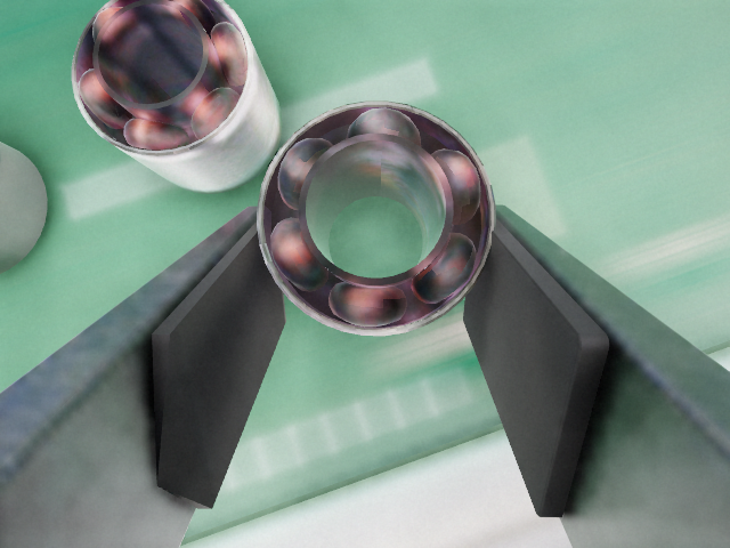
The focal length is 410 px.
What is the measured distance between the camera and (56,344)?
0.126m

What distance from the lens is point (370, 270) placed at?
12.6 centimetres

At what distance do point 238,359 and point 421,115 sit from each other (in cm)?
5.5

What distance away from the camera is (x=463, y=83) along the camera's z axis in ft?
0.432

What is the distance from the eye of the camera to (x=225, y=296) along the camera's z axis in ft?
0.198

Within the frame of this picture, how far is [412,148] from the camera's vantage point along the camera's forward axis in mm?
72

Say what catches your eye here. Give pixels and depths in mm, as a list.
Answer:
- stator [293, 185]: 77 mm

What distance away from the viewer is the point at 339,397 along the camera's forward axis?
0.123m

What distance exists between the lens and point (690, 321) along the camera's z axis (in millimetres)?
123

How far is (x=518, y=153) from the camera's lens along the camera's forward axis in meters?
0.129

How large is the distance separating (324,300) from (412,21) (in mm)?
106

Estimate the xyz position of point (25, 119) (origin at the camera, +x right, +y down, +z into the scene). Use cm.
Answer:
(-11.2, -5.1, 13.4)

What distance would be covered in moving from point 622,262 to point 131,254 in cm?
15.3

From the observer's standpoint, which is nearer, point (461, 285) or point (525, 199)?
point (461, 285)

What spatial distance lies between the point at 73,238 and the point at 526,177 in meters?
0.145

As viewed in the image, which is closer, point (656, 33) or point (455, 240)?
point (455, 240)

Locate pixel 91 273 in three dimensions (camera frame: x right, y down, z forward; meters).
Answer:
(-0.086, 0.000, 0.128)

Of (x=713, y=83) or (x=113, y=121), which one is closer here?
(x=113, y=121)
